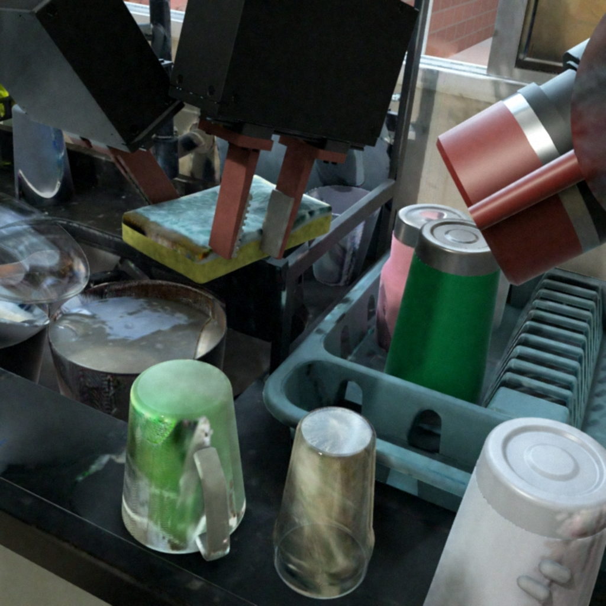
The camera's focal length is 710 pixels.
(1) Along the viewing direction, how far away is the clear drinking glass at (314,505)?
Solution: approx. 0.443 m
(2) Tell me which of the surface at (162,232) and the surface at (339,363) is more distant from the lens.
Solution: the surface at (339,363)
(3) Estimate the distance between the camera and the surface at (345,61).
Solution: approx. 0.411 m
